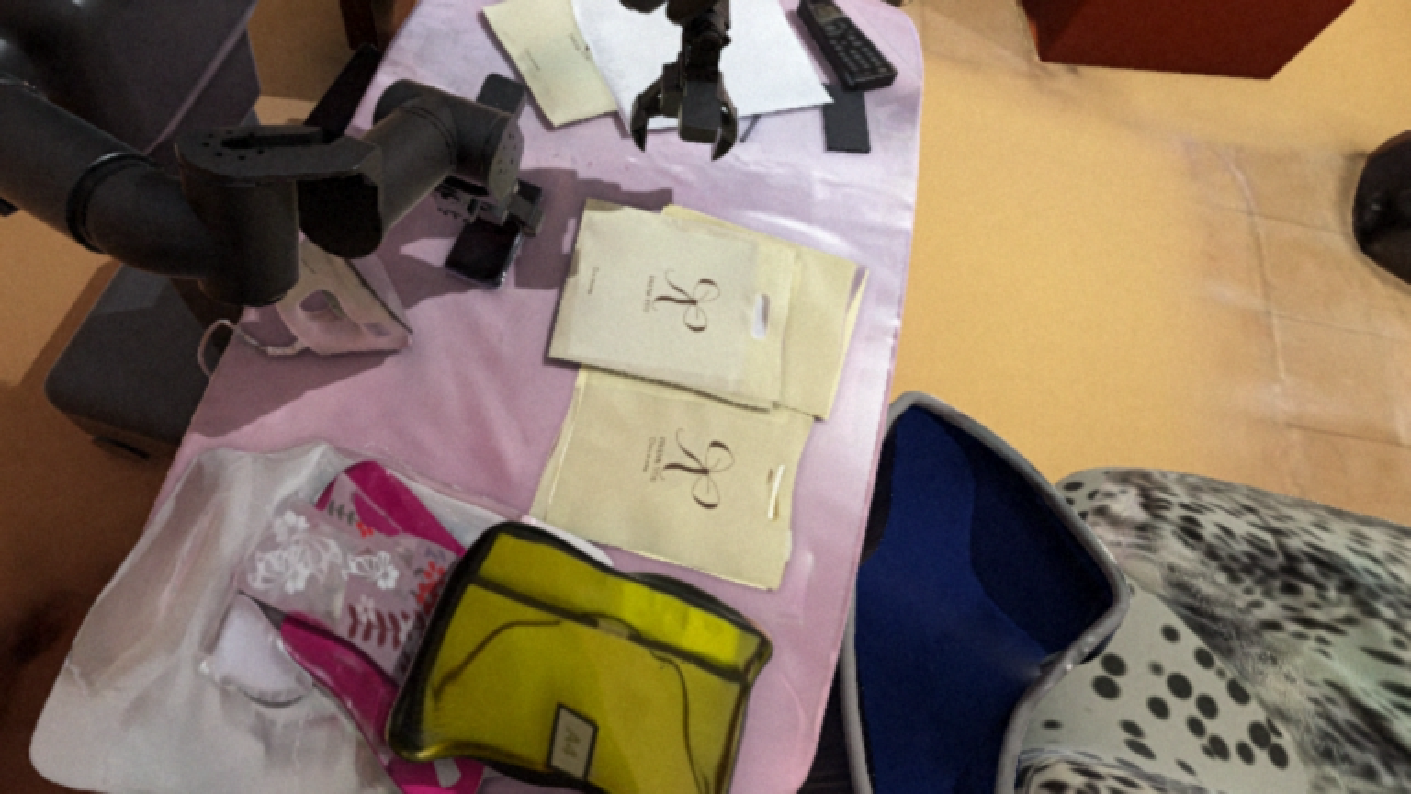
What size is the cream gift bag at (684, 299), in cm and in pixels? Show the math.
True size ~ 30.9 cm
Opposite edges: (569, 276), (786, 321)
Apparent size = sqrt((786 - 569)**2 + (321 - 276)**2) = 222 px
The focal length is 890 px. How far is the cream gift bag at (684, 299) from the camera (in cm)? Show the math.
Distance from the camera = focal length * true size / apparent size = 890 * 30.9 / 222 = 123.9 cm
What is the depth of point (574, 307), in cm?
119.7
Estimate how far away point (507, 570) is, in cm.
98.6
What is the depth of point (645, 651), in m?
0.99
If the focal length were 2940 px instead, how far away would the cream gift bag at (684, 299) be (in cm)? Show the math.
Distance from the camera = focal length * true size / apparent size = 2940 * 30.9 / 222 = 409.2 cm
